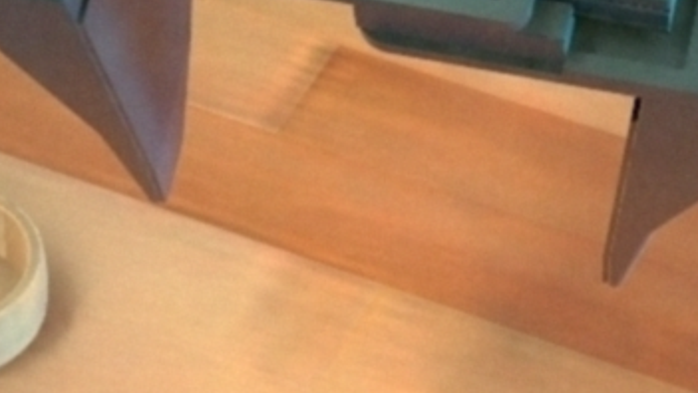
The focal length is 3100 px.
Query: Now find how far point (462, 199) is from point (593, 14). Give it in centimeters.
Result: It's about 20.6 cm.
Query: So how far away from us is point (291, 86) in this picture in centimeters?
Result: Approximately 64.4 cm.
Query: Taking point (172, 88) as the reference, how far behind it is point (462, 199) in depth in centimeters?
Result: Depth difference is 12.7 cm.
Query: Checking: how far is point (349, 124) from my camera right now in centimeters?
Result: I'd say 63.6 cm.
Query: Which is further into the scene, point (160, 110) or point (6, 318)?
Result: Point (6, 318) is more distant.
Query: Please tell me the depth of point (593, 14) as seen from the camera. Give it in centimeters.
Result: It's about 41.6 cm away.
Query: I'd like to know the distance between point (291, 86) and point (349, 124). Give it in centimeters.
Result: Around 1.6 cm.
